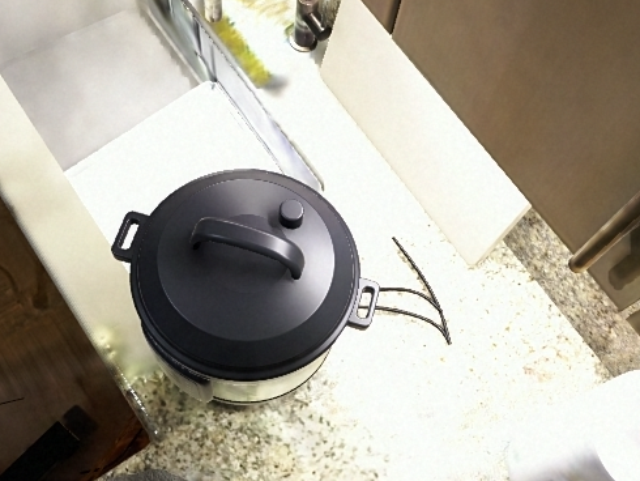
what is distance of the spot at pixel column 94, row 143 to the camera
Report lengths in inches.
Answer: 55.7
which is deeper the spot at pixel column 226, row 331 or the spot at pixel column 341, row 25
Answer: spot at pixel column 341, row 25
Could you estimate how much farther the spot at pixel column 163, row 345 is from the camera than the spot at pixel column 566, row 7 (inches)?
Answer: 17.1
